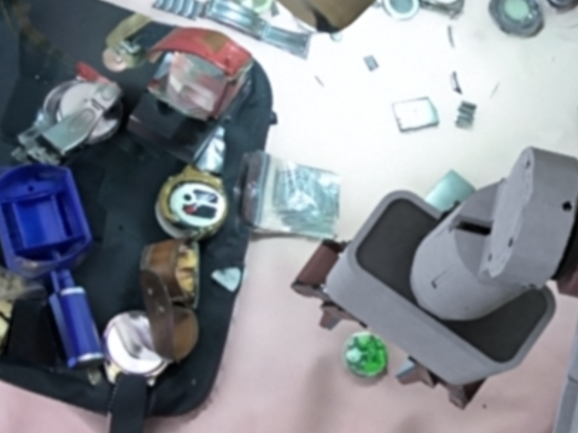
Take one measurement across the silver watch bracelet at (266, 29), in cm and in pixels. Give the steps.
Real span ≈ 6.7 cm
Edges: (207, 5), (309, 48)
Span in the image = sqrt((309 - 207)^2 + (48 - 5)^2) = 111 px
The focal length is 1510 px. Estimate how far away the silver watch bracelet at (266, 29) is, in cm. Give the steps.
Distance = focal length * real span / span in the image = 1510 * 6.7 / 111 = 91.1 cm
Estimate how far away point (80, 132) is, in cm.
85.8
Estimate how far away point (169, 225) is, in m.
0.85
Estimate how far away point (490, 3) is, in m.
0.93
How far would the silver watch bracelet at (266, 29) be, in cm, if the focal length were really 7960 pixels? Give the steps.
Distance = focal length * real span / span in the image = 7960 * 6.7 / 111 = 480.5 cm
